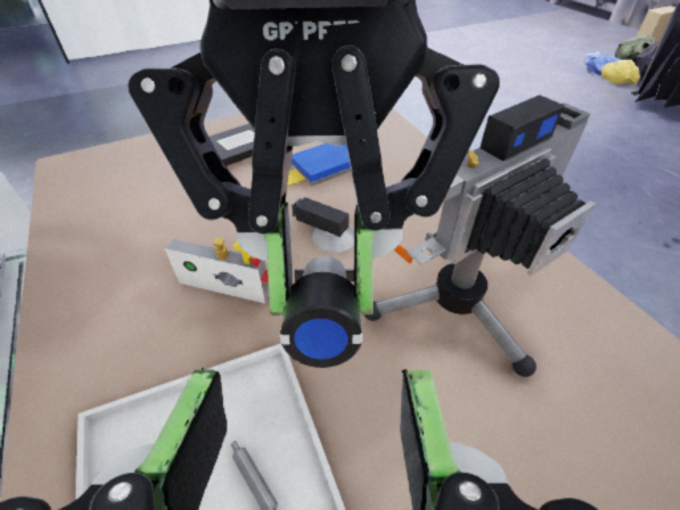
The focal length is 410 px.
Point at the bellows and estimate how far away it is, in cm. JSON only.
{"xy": [531, 229], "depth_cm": 27.7}
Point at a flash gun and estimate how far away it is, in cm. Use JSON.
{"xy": [331, 221], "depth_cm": 48.3}
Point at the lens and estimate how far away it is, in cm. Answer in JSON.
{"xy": [327, 318], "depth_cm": 16.3}
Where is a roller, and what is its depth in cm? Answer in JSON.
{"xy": [263, 489], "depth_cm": 30.2}
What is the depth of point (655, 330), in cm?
41.7
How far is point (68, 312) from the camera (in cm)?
43.3
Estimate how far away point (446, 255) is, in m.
0.324
